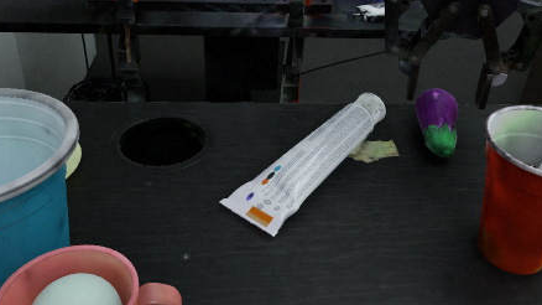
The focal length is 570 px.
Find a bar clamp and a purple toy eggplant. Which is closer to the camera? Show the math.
Bar clamp: at (130, 63), depth ≈ 66.2 cm
Purple toy eggplant: at (428, 104), depth ≈ 51.9 cm
Comparison: 51.9 < 66.2
Answer: purple toy eggplant
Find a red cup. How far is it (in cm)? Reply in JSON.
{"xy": [532, 196], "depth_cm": 34.8}
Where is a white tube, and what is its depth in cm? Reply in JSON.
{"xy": [327, 151], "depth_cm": 45.6}
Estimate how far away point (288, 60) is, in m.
0.70
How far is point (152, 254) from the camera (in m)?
0.38
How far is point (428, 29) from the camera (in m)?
0.48
